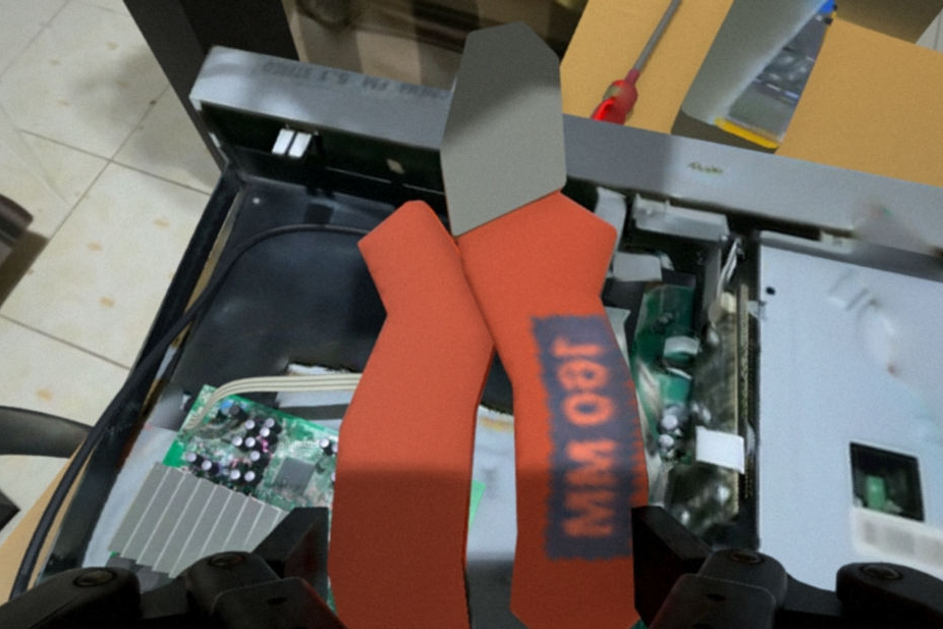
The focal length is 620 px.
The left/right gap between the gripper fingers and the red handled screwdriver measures 11.3 centimetres to the right.
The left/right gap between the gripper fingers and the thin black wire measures 16.7 centimetres to the left.
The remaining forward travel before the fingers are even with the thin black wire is 7.8 centimetres.
